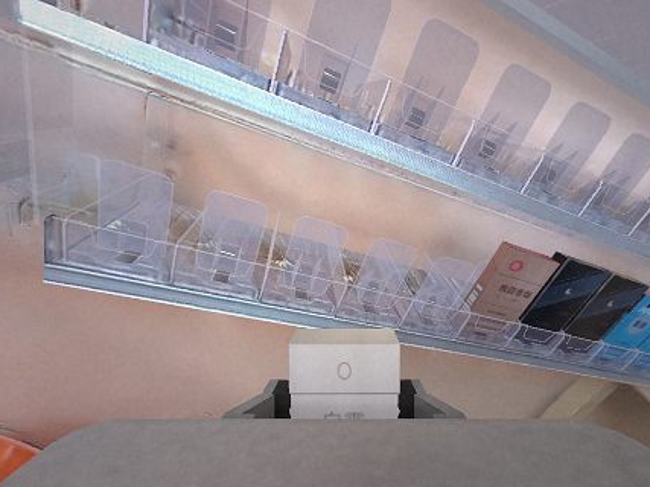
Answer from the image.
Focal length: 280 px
Camera distance of the black cigarette pack near 608,300? Tell me briefly. Roughly 25.6 cm.
Between the spot at 131,434 and the spot at 638,318, what's closest to the camera? Tell me briefly. That's the spot at 131,434.
Please tell me the depth of the pinkish cigarette pack near 518,288 as seen from the camera. Tell me briefly. Depth: 24.0 cm.
depth of the spot at 560,439
Tell me briefly. Maybe 8.9 cm.
Identify whichever of the spot at 615,297 and the spot at 134,426 lies farther from the camera. Tell me briefly. The spot at 615,297 is further away.
Could you tell me how far apart the black cigarette pack near 608,300 and the pinkish cigarette pack near 518,288 really are? Tell me briefly. ~10.9 cm
